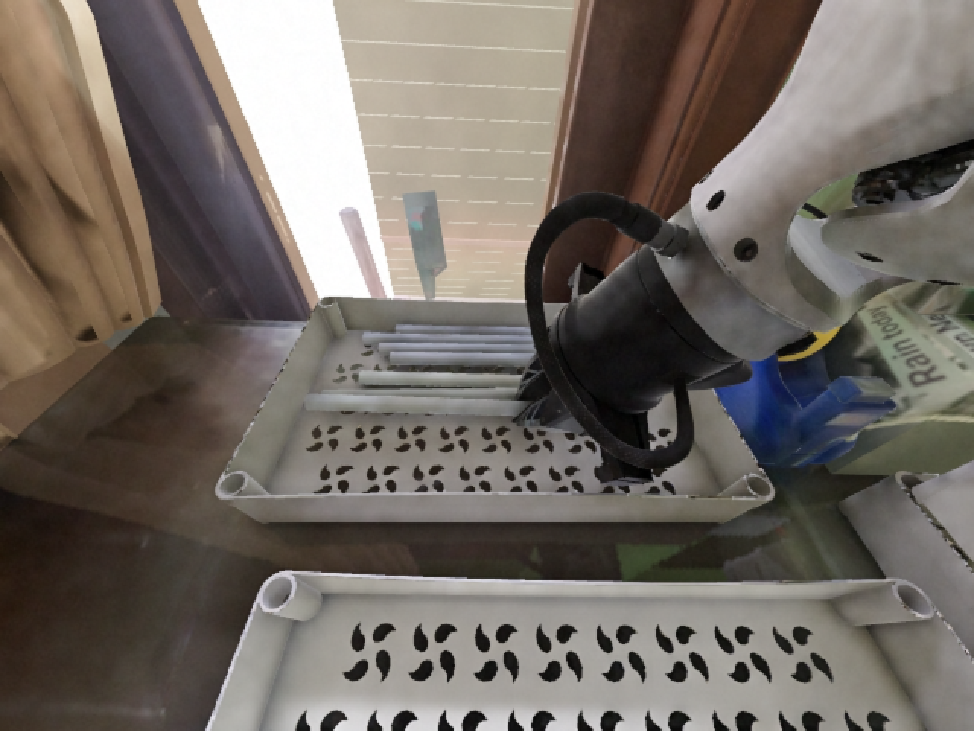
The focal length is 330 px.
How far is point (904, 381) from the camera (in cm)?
23.4
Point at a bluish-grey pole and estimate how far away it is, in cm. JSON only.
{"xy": [499, 332], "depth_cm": 35.2}
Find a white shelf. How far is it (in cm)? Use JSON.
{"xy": [297, 658], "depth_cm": 18.2}
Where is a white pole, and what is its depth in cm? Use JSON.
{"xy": [449, 408], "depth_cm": 26.5}
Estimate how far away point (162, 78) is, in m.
0.296
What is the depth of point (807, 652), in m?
0.191
